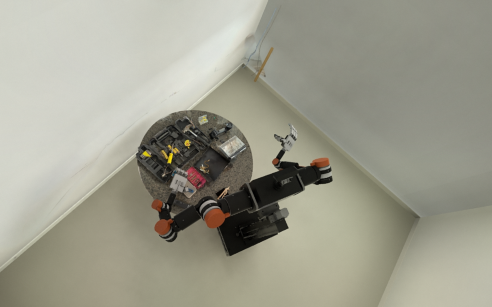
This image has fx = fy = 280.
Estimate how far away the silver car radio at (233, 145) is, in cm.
257.3
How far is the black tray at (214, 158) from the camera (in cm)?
241.2
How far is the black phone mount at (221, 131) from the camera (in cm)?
261.3
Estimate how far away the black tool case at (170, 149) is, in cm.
229.4
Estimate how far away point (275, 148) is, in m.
3.446
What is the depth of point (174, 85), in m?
2.463
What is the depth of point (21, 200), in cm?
181.5
